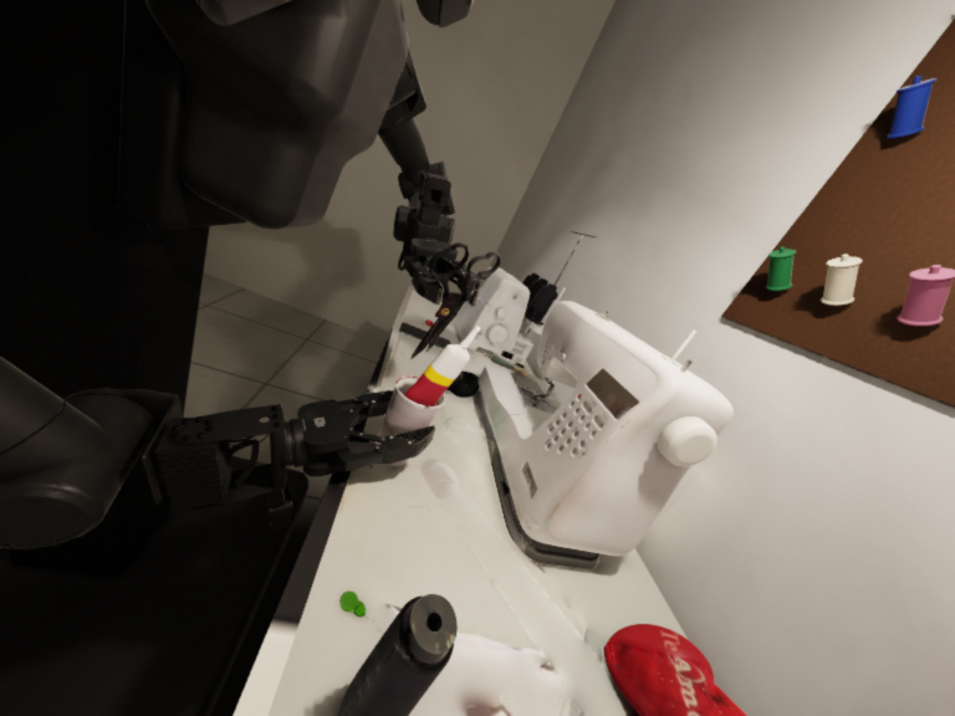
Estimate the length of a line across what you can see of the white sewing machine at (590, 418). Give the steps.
Real size ≈ 32.3 cm
Opposite edges: (506, 523), (649, 345)
Size in the image = √((649 - 506)² + (523 - 345)²) = 228 px
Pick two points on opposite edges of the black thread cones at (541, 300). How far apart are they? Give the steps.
Real size ≈ 13.1 cm
Opposite edges: (531, 321), (551, 283)
Size in the image = √((551 - 531)² + (321 - 283)²) = 43 px
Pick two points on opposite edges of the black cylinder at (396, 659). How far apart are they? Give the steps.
Real size ≈ 4.5 cm
Opposite edges: (375, 645), (431, 684)
Size in the image = √((431 - 375)² + (684 - 645)²) = 68 px
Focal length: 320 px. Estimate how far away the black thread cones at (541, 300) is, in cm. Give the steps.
Distance = focal length · real size / size in the image = 320 · 13.1 / 43 = 97.5 cm
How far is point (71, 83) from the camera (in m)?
0.32
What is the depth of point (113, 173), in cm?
35.4
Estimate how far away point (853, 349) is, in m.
0.40
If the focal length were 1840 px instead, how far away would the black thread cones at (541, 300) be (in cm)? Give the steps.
Distance = focal length · real size / size in the image = 1840 · 13.1 / 43 = 560.6 cm
